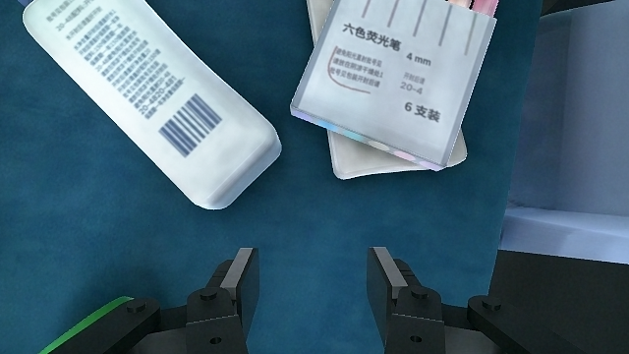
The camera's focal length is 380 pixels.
Question: Measure the multicolored highlighter pack at 414,86 to the white flat box at 375,161, straight line. A rough figure will do. Reply in plain English.
Answer: The multicolored highlighter pack at 414,86 and the white flat box at 375,161 sit about 2 inches from each other.

Question: Measure the surface at 28,120 to the white bottle at 167,127, straight line. A rough figure will do. Reply in plain English.
Answer: The surface at 28,120 and the white bottle at 167,127 sit about 5 inches from each other.

Question: Measure the surface at 201,291 to the surface at 497,257, straight line. A rough figure will do. Reply in plain English.
Answer: The surface at 201,291 and the surface at 497,257 sit about 19 inches from each other.

Question: Measure the surface at 428,170 to the surface at 468,282, straight line. A rough figure will do. Reply in plain English.
Answer: The surface at 428,170 and the surface at 468,282 sit about 3 inches from each other.

